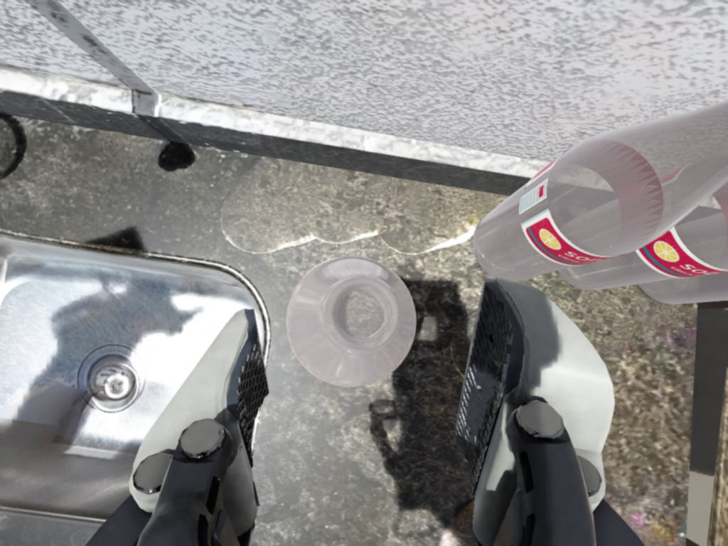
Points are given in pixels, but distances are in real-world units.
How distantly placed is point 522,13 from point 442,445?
0.386m

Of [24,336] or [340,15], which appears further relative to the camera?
[24,336]

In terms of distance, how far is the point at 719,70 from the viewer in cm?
27.7

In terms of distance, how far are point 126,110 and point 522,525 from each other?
0.476m

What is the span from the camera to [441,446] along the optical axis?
1.514 feet

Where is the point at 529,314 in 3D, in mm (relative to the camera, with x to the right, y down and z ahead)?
(34, 8, 91)

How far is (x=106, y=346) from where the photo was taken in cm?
60.4

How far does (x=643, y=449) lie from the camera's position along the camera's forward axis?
0.472 meters

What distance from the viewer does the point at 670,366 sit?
19.10 inches

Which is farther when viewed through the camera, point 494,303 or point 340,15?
point 340,15

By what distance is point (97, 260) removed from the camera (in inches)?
21.54

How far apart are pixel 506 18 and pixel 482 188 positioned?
0.238 metres

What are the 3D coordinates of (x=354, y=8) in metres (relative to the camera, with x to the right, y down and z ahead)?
(-0.006, -0.161, 0.271)

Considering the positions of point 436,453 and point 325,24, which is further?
point 436,453

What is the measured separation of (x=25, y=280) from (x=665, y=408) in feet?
2.640

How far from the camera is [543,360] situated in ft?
0.277

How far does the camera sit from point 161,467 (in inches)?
3.30
